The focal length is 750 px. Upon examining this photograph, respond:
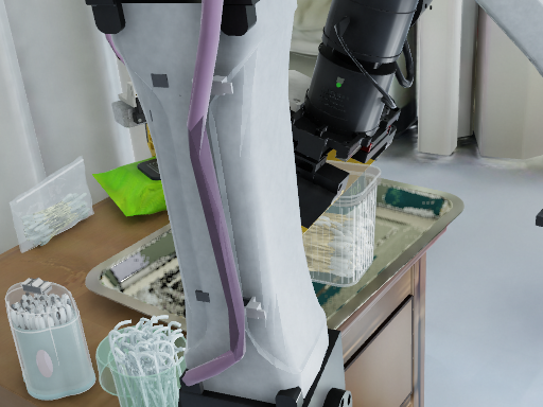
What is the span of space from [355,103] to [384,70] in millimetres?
31

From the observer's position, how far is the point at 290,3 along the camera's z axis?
28.9cm

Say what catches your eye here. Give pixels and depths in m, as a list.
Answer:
- pale blue cotton swab holder (54,396): 0.612 m
- clear-topped oval container (47,306): 0.584 m
- white floss picks (144,335): 0.545 m

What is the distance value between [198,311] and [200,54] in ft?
0.453

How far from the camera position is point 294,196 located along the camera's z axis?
13.38 inches

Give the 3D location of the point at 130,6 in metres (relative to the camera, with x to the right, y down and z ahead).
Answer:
(-0.051, -0.071, 0.271)

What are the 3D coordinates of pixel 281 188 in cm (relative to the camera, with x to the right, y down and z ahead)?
(0.4, -0.7, 32.1)

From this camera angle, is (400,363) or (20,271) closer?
(20,271)

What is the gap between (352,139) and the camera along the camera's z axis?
538 millimetres

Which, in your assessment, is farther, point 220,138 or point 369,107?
point 369,107

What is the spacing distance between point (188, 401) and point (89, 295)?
40.9cm

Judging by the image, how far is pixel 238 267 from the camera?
0.321 metres

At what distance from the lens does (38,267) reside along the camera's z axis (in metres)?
0.816

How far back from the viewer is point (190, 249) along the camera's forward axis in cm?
32.6

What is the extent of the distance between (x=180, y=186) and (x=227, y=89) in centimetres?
5.8

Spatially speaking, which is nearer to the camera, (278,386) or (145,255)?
(278,386)

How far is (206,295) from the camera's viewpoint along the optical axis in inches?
13.14

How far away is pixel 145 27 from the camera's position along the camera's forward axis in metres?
0.273
